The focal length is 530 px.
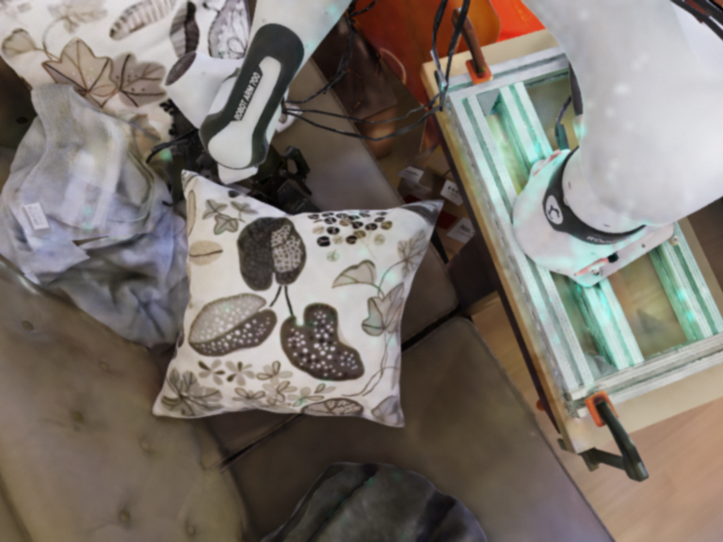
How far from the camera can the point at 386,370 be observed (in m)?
0.917

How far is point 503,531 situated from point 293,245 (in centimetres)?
66.8

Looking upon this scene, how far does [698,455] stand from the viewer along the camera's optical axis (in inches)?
57.47

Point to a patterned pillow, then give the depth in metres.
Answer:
(298, 352), 0.847 metres

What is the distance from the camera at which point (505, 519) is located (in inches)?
38.97

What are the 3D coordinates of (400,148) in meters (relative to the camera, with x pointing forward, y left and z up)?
(1.634, -0.123, 0.382)

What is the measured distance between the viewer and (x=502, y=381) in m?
1.073

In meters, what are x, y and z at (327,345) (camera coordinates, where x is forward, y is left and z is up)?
(0.854, 0.054, -0.120)

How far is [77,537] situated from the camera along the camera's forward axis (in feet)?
2.393

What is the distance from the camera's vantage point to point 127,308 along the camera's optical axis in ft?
3.288

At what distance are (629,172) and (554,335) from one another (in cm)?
37.4

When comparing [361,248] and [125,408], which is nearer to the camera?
[361,248]

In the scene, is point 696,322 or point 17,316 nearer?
point 696,322

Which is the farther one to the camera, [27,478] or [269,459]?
[269,459]

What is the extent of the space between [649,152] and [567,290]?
0.425 meters

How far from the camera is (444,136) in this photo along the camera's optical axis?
0.808 meters

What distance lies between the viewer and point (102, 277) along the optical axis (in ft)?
3.205

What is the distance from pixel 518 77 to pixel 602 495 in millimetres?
1217

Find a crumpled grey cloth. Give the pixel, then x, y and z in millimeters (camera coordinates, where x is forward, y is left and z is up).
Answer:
(73, 188), at (906, 478, 137)
